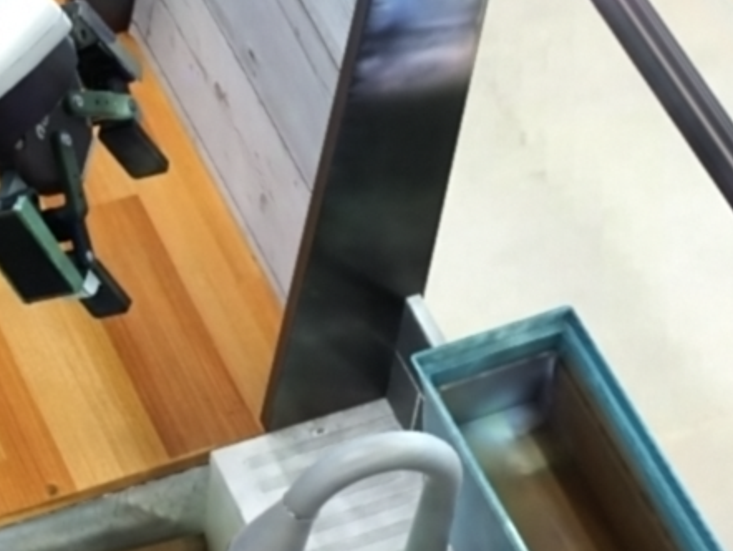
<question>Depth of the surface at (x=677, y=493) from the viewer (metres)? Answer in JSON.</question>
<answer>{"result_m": 1.42}</answer>
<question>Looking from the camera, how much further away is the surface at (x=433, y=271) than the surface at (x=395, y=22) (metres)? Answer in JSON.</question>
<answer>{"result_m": 1.09}</answer>
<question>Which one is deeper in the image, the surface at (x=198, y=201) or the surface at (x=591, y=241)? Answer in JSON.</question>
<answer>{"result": "surface at (x=591, y=241)"}</answer>
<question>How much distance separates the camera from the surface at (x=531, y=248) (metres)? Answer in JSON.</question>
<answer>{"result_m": 2.49}</answer>
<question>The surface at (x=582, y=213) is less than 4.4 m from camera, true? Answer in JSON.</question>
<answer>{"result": true}</answer>
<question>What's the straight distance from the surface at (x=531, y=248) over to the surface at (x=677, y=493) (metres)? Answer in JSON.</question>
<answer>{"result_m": 1.08}</answer>
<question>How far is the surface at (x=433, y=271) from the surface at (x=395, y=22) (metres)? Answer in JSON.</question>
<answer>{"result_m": 1.10}</answer>
